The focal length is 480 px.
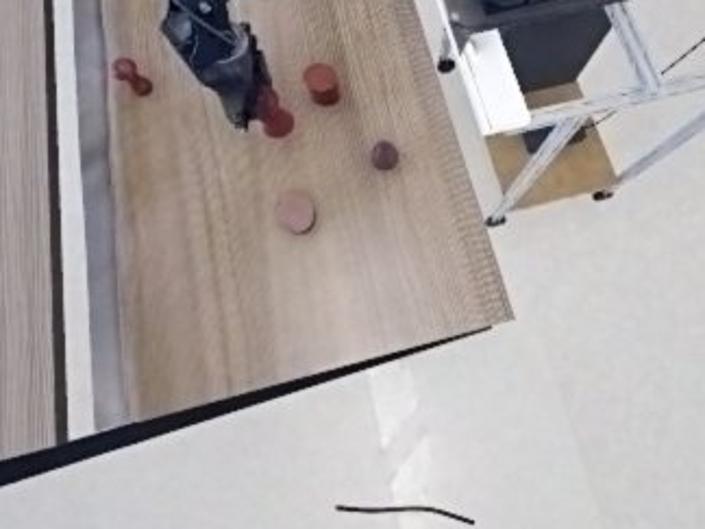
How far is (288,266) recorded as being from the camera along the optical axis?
0.551 metres

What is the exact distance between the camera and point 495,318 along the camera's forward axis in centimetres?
52.0

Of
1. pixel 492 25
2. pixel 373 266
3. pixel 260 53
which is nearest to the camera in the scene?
pixel 260 53

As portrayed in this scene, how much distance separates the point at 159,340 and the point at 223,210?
15.3 cm

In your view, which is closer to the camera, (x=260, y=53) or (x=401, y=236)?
(x=260, y=53)

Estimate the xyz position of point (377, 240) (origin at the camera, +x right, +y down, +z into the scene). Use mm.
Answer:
(31, -29, 545)

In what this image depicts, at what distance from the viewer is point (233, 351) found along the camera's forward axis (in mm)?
544

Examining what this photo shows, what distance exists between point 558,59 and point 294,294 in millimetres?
833

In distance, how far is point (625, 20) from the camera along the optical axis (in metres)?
0.569

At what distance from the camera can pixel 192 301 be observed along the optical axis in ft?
1.824

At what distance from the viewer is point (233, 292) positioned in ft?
1.813

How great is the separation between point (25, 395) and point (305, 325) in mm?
240

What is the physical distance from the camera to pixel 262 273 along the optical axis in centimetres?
55.3

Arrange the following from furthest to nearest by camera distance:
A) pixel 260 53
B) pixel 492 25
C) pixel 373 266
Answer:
1. pixel 492 25
2. pixel 373 266
3. pixel 260 53

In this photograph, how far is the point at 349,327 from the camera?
21.06 inches

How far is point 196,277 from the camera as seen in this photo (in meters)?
0.559

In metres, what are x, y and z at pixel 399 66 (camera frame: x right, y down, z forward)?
(0.060, -0.253, 0.574)

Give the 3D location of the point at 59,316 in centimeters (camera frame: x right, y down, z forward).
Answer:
(-24.4, 3.9, 44.2)

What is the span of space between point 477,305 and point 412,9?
0.390m

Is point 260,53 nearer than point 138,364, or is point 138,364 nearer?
point 260,53

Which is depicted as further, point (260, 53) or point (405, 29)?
point (405, 29)

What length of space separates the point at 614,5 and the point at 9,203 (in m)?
0.727

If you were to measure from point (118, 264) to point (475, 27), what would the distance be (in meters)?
0.523
